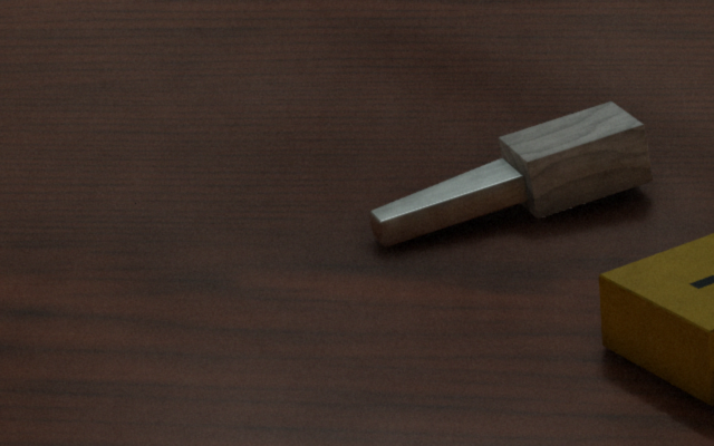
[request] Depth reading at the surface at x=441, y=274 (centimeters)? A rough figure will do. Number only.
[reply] 41
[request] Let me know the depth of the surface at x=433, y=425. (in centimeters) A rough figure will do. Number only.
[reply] 35
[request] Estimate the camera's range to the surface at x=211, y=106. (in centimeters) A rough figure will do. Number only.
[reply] 51
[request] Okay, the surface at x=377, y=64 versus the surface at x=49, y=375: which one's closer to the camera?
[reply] surface at x=49, y=375
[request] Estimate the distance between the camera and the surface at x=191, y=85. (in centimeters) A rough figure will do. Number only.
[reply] 52
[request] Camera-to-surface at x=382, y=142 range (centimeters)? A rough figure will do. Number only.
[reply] 47
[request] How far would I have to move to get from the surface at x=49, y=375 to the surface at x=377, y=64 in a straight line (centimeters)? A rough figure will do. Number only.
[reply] 17
